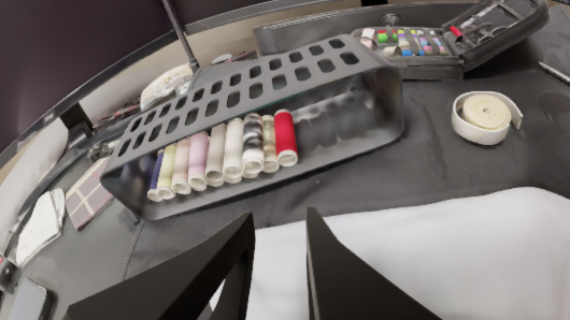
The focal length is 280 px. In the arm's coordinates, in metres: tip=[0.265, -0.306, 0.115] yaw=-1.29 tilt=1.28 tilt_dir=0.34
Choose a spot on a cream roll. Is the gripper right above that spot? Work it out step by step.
Cream roll: at (490, 106)
Where the gripper would land: (313, 284)
Offset right in the picture ≈ 0.162 m
Offset up in the picture ≈ 0.119 m
Picture right, in the arm's axes = (cos(yaw), sin(yaw)) = (cos(-1.29), sin(-1.29)) = (0.277, -0.961)
Picture up, in the arm's axes = (-sin(yaw), cos(yaw)) = (0.961, 0.277)
Move = offset right × picture right + offset up × picture up = 0.162 × (0.277, -0.961) + 0.119 × (0.961, 0.277) = (0.159, -0.123) m
New position = tip + move = (0.265, -0.306) + (0.159, -0.123) = (0.424, -0.429) m
Length of the move = √(0.159² + (-0.123)²) = 0.201 m
Lined up (within 0.02 m)? 0.201 ≥ 0.02, so no
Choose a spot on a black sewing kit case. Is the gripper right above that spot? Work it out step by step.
Black sewing kit case: at (433, 66)
Where the gripper would land: (313, 284)
Offset right in the picture ≈ 0.135 m
Offset up in the picture ≈ 0.194 m
Picture right, in the arm's axes = (cos(yaw), sin(yaw)) = (cos(-1.29), sin(-1.29)) = (0.277, -0.961)
Picture up, in the arm's axes = (-sin(yaw), cos(yaw)) = (0.961, 0.277)
Move = offset right × picture right + offset up × picture up = 0.135 × (0.277, -0.961) + 0.194 × (0.961, 0.277) = (0.224, -0.076) m
New position = tip + move = (0.265, -0.306) + (0.224, -0.076) = (0.489, -0.382) m
Length of the move = √(0.224² + (-0.076)²) = 0.237 m
Lined up (within 0.02 m)? 0.237 ≥ 0.02, so no
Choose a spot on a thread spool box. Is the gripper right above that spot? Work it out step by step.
Thread spool box: at (323, 97)
Where the gripper would land: (313, 284)
Offset right in the picture ≈ 0.013 m
Offset up in the picture ≈ 0.183 m
Picture right, in the arm's axes = (cos(yaw), sin(yaw)) = (cos(-1.29), sin(-1.29)) = (0.277, -0.961)
Picture up, in the arm's axes = (-sin(yaw), cos(yaw)) = (0.961, 0.277)
Move = offset right × picture right + offset up × picture up = 0.013 × (0.277, -0.961) + 0.183 × (0.961, 0.277) = (0.179, 0.038) m
New position = tip + move = (0.265, -0.306) + (0.179, 0.038) = (0.444, -0.268) m
Length of the move = √(0.179² + 0.038²) = 0.183 m
Lined up (within 0.02 m)? 0.183 ≥ 0.02, so no
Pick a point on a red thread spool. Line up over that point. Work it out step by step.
Red thread spool: at (283, 140)
Where the gripper would land: (313, 284)
Offset right in the picture ≈ -0.022 m
Offset up in the picture ≈ 0.122 m
Picture right, in the arm's axes = (cos(yaw), sin(yaw)) = (cos(-1.29), sin(-1.29)) = (0.277, -0.961)
Picture up, in the arm's axes = (-sin(yaw), cos(yaw)) = (0.961, 0.277)
Move = offset right × picture right + offset up × picture up = -0.022 × (0.277, -0.961) + 0.122 × (0.961, 0.277) = (0.111, 0.055) m
New position = tip + move = (0.265, -0.306) + (0.111, 0.055) = (0.376, -0.251) m
Length of the move = √(0.111² + 0.055²) = 0.124 m
Lined up before moving (within 0.02 m)? 0.124 ≥ 0.02, so no
